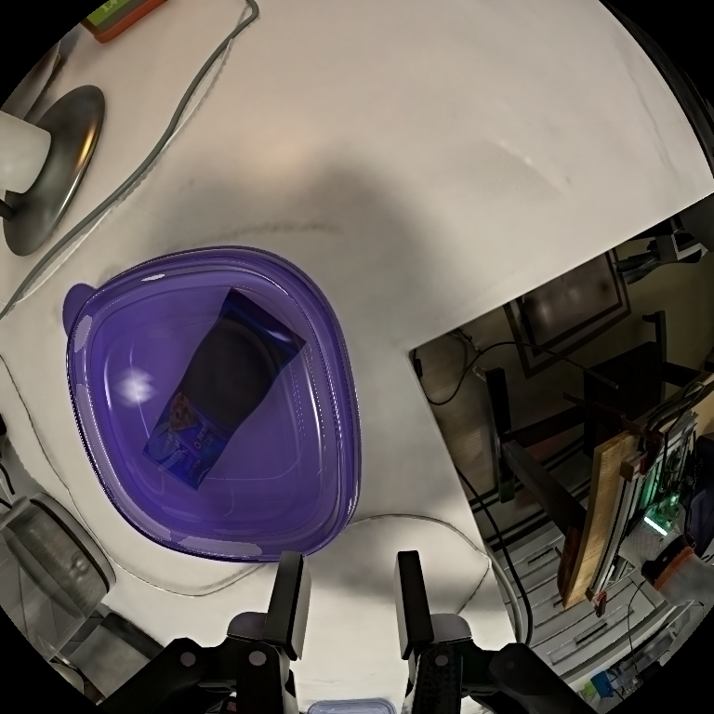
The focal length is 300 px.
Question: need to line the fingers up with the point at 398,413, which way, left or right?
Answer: Right.

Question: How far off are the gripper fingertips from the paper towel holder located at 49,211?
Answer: 32.5 cm.

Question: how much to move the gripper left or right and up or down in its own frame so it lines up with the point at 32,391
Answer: Left by 32.2 cm / up by 2.1 cm.

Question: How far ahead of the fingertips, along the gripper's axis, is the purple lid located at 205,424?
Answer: 4.9 cm.

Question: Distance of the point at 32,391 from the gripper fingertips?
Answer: 33.4 cm.

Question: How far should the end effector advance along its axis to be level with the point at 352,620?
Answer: 6.6 cm.

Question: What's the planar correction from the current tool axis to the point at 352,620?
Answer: Left by 0.2 cm / down by 20.3 cm.

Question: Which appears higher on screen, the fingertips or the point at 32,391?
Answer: The point at 32,391.

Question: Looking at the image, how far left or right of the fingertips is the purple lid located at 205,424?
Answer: Left by 7.2 cm.

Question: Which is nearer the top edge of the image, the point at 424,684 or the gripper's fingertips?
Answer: The gripper's fingertips.

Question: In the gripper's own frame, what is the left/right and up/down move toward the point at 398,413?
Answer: Right by 2.6 cm / up by 2.2 cm.

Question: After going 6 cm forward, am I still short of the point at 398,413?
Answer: Yes.

